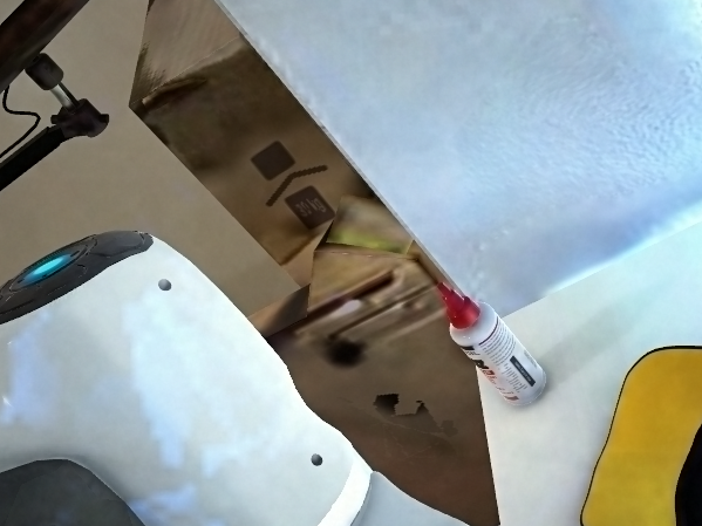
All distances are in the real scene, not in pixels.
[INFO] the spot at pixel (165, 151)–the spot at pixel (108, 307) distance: 6 feet
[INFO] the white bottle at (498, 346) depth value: 3 feet
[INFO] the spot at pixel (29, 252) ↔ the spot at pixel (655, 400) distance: 5 feet
